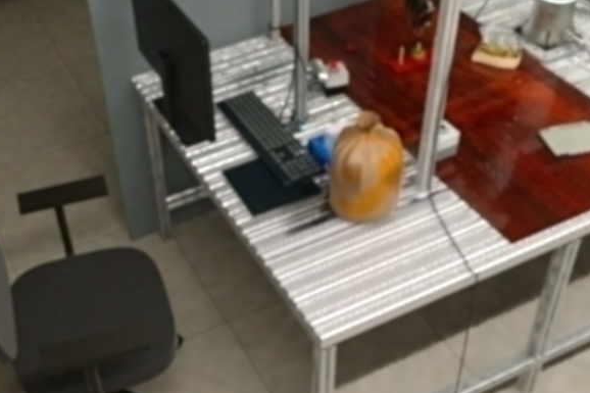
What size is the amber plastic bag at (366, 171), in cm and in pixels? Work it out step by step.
Actual span ≈ 28.7 cm
Endpoints: (366, 112), (366, 222)
Apparent span = 222 - 112 = 110 px
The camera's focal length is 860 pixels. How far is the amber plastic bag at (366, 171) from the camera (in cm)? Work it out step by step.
Distance = focal length * actual span / apparent span = 860 * 28.7 / 110 = 224.4 cm
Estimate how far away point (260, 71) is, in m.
2.79
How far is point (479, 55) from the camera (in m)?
2.71
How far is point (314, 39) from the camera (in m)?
2.90
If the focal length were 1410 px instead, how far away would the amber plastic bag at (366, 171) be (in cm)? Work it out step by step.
Distance = focal length * actual span / apparent span = 1410 * 28.7 / 110 = 367.9 cm
